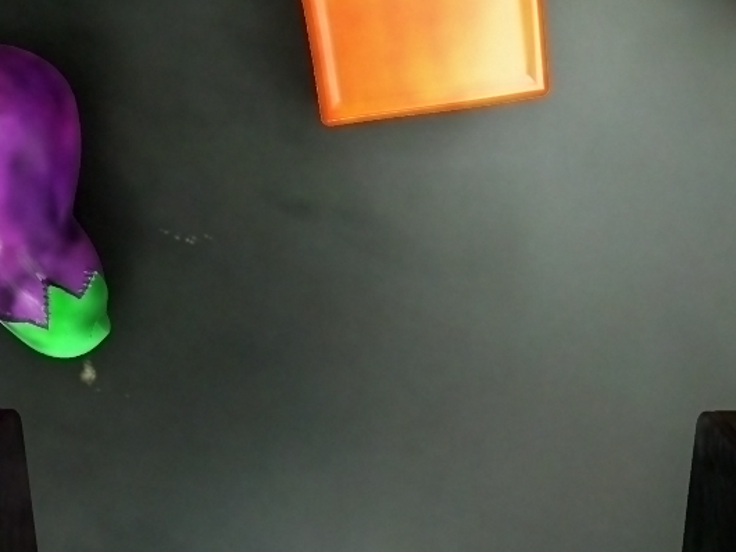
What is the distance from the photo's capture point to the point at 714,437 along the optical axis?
84 mm

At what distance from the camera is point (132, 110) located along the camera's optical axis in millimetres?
221

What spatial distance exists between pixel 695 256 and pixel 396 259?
0.262 ft

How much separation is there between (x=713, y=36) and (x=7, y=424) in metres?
0.194

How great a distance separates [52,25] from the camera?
21.5cm

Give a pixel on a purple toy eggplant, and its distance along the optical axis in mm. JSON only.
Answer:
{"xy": [10, 217], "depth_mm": 196}

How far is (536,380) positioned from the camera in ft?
0.793

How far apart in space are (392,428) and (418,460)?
1.3 cm

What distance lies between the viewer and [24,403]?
24.2 centimetres

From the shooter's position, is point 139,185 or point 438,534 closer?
point 139,185

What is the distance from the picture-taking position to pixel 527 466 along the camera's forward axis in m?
0.249

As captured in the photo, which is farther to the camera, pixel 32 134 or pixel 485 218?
pixel 485 218

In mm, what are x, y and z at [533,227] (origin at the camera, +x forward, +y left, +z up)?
(230, -44, 13)

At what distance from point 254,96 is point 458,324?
0.081 meters

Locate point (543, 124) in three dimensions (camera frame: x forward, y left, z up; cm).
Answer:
(22.3, -4.5, 3.9)

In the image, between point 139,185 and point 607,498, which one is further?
point 607,498

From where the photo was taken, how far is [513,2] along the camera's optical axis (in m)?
0.171

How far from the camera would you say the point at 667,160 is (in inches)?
8.89
